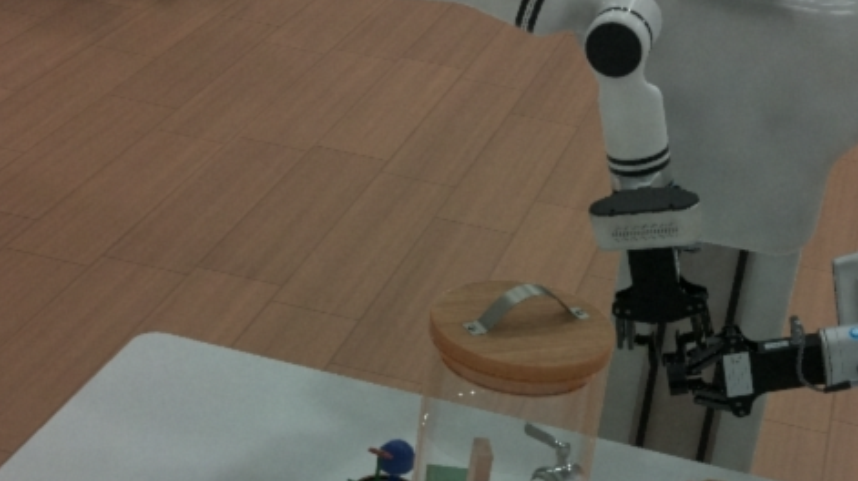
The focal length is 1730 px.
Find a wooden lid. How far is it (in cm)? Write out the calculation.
Position in the image: (536, 352)
Edge pixels: (428, 318), (613, 345)
Size in pixels = √((613 - 428)² + (345 - 318)²) = 187 px
True size ≈ 15.0 cm
Depth = focal length × true size / size in pixels = 1730 × 15.0 / 187 = 138.8 cm
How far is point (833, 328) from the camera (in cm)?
163.5
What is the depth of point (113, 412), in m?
1.813
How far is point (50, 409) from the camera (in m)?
3.206
